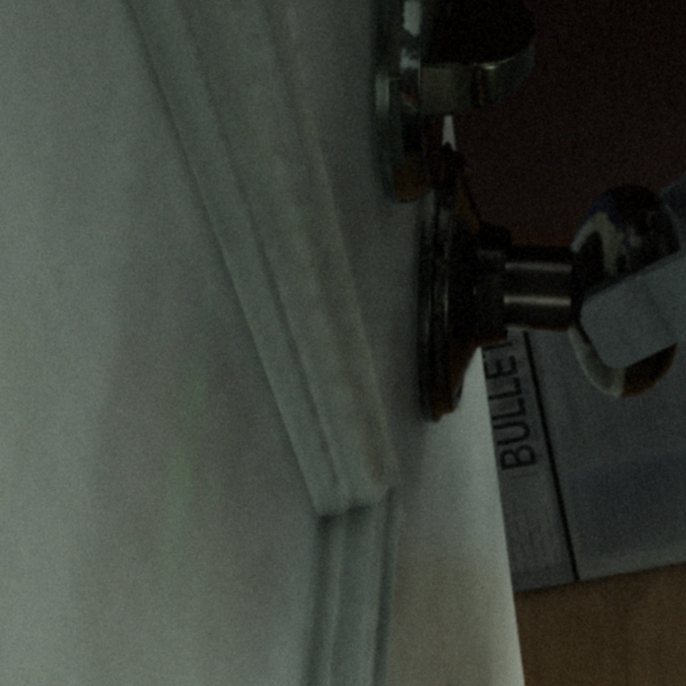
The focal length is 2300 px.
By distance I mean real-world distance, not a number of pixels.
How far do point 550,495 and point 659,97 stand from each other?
0.933 ft

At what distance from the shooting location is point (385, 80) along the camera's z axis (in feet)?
1.436

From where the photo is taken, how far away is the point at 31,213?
26.4 centimetres

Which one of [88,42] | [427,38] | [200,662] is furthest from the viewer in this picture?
[427,38]

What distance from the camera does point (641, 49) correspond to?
1.302 m

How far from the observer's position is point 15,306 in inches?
10.20

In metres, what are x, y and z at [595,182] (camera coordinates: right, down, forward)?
(0.160, -0.102, 1.460)

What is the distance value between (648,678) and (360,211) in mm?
1058

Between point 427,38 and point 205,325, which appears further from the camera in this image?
point 427,38

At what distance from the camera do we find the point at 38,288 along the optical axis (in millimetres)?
269

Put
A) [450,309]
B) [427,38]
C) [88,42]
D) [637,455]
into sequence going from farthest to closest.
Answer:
1. [637,455]
2. [450,309]
3. [427,38]
4. [88,42]

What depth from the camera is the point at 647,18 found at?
50.00 inches

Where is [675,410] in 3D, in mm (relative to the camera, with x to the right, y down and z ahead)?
(218, 44, 1506)

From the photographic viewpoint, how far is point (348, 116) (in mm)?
407

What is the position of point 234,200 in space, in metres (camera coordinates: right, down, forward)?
(-0.017, -0.023, 0.368)

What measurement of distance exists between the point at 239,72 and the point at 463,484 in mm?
402

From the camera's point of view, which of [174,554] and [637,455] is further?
[637,455]

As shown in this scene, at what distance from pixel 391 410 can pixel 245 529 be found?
0.088 metres

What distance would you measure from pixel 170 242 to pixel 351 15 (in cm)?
8.0

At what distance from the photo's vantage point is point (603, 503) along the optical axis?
4.881 ft

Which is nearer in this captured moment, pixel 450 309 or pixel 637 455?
pixel 450 309

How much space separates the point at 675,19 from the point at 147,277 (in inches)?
38.67

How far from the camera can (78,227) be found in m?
0.286
